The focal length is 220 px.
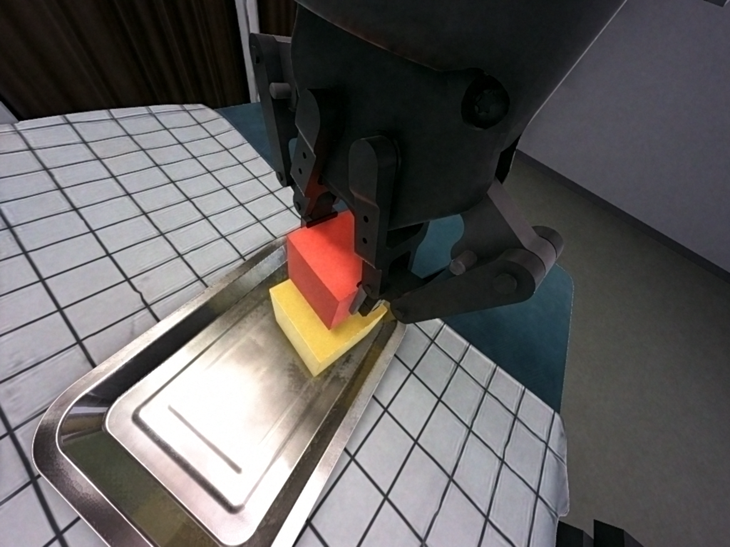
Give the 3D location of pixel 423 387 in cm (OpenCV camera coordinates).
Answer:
(6.2, 12.0, 22.9)

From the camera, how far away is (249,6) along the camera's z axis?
436 mm

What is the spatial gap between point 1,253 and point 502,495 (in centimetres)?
50.2

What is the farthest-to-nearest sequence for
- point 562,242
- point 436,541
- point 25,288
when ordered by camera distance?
point 25,288 > point 436,541 > point 562,242

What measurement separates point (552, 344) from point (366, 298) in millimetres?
333

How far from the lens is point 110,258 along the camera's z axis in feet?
0.717

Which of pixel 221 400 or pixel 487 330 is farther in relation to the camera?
pixel 487 330

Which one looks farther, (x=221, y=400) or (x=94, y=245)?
(x=94, y=245)

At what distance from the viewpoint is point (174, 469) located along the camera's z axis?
0.504ft

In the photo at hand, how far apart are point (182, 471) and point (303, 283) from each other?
16.1 centimetres

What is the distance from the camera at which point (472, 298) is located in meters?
0.063

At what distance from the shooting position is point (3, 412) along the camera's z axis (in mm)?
149

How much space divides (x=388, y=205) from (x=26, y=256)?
34.8 cm

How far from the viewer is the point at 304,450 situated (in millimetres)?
176

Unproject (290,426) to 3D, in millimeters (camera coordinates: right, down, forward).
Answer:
(-62, 128, 182)

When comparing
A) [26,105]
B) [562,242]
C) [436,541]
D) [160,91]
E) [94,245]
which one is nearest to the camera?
[562,242]

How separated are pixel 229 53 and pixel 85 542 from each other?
737mm

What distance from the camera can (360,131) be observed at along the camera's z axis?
67 mm

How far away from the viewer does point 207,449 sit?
6.40 inches

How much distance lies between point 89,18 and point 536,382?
2.450 feet

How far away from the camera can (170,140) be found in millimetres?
326

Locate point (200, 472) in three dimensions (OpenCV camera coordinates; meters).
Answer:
(-0.117, 0.142, 0.155)

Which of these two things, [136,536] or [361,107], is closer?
[361,107]
